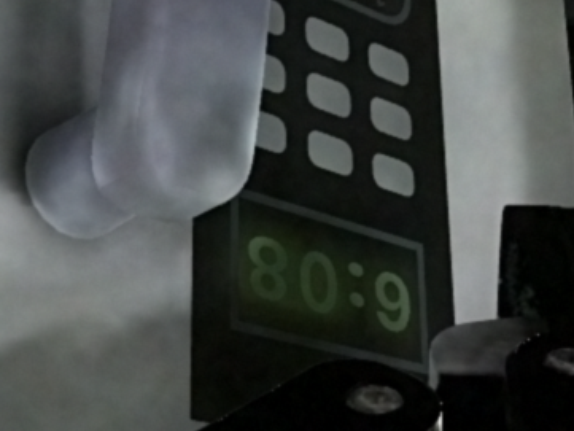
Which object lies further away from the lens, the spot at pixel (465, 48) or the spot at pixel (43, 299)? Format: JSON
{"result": "spot at pixel (465, 48)"}
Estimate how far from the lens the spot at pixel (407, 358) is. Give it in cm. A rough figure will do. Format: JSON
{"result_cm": 19}
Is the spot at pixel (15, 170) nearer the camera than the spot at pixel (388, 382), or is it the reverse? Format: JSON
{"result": "spot at pixel (388, 382)"}
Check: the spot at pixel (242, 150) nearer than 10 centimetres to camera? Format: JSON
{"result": false}
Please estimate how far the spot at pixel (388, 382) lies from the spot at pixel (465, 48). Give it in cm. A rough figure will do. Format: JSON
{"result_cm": 11}
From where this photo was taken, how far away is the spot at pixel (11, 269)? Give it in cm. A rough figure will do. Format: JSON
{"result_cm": 16}
